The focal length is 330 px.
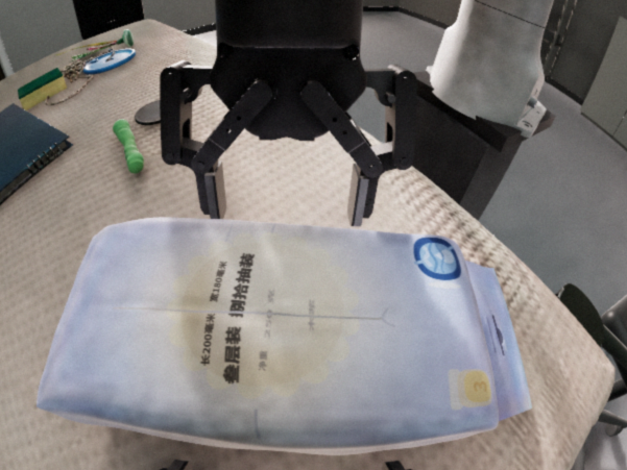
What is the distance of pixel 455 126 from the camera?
0.38 metres

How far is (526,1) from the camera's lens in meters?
0.24

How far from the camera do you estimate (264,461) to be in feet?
0.47

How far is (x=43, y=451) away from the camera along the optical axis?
0.393ft

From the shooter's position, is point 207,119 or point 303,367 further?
point 207,119

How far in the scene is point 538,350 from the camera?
190mm

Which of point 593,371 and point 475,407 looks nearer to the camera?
point 475,407

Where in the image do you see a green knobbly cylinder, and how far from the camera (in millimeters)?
(137, 161), 269 millimeters

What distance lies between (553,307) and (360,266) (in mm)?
188

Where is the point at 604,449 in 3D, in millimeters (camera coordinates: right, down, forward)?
(1099, 765, 688)

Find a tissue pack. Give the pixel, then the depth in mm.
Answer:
(387, 357), 125 mm

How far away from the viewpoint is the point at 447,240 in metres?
0.17

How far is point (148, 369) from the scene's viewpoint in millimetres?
111

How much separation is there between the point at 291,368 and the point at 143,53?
63.6 centimetres

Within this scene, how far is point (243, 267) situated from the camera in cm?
14.6

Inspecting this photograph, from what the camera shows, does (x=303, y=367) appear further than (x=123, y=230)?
No

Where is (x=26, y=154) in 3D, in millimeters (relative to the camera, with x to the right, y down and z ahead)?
(-336, -100, 277)

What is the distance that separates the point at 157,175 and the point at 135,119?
120 mm
